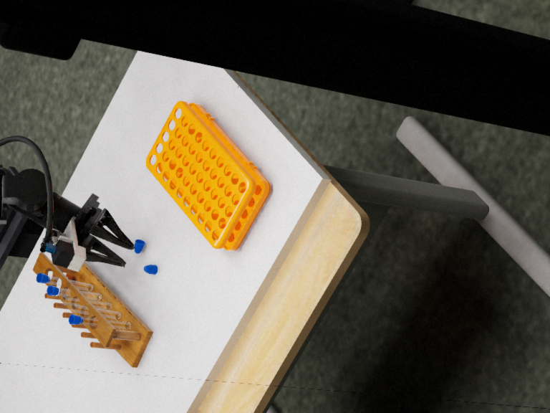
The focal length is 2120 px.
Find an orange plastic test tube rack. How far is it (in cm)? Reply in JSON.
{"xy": [215, 185], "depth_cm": 323.2}
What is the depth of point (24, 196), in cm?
325.9
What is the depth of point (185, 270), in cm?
332.9
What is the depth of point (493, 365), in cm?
362.0
